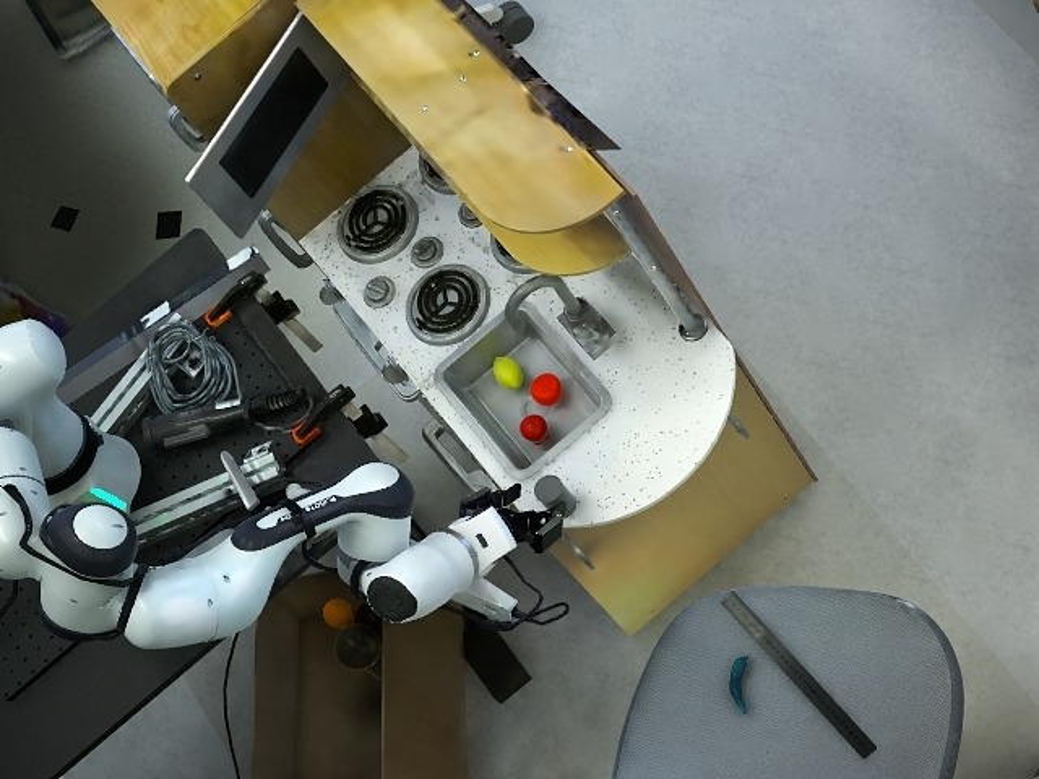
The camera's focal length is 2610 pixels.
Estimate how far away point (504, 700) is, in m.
4.252
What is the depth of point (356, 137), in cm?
401.5
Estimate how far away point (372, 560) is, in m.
3.465
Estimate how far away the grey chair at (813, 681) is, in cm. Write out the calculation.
Physical size: about 45.4 cm
Edges: (640, 681), (962, 681)
Apparent size = 962 - 640 = 322 px
Distance from the camera = focal length * physical size / apparent size = 2610 * 45.4 / 322 = 368.0 cm
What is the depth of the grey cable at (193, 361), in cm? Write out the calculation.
Physical size: about 12.4 cm
Edges: (148, 373), (230, 353)
Apparent size = sqrt((230 - 148)^2 + (373 - 353)^2) = 84 px
Distance from the camera = focal length * physical size / apparent size = 2610 * 12.4 / 84 = 385.3 cm
